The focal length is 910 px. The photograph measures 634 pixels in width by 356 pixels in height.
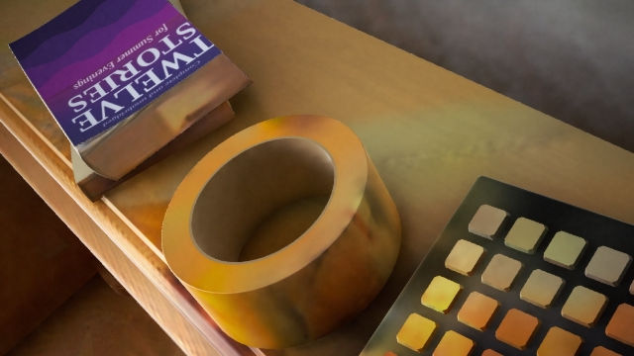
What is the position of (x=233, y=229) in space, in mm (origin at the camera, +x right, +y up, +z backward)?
(-44, -28, -481)

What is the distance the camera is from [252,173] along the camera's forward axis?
47.6 cm

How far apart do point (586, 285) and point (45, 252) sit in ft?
2.932

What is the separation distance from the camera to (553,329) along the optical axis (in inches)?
13.62

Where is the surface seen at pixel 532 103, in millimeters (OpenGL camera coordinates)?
(148, 51, -622)

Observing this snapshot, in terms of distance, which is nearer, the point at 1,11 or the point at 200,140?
the point at 200,140

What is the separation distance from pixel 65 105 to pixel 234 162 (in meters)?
0.153

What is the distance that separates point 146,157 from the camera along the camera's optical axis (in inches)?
21.59

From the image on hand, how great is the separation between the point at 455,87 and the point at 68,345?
765 mm

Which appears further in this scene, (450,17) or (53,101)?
(450,17)

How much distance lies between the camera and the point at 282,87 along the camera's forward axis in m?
0.569

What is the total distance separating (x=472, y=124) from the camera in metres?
0.480

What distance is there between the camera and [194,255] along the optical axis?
1.406ft

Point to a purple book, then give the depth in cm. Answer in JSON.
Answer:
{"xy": [129, 105], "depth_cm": 53.8}

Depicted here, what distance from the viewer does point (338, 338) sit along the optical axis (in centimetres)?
42.3

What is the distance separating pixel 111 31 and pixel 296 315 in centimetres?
28.7

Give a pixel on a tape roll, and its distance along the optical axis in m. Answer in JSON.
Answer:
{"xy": [363, 208], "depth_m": 0.409}

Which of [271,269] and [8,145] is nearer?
[271,269]

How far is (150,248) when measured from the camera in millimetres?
527
